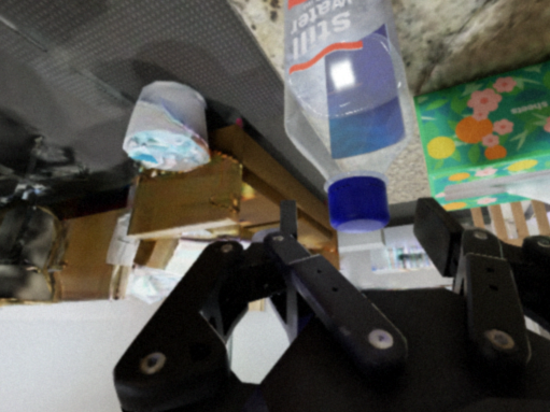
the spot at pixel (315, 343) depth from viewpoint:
0.079 m
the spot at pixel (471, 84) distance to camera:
0.295 m
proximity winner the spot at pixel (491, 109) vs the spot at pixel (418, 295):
the spot at pixel (418, 295)
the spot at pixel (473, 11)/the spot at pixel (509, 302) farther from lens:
the spot at pixel (473, 11)
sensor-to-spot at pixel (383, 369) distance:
0.065 m
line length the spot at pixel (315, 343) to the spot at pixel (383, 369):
0.018 m
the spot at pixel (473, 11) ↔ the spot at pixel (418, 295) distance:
0.255 m
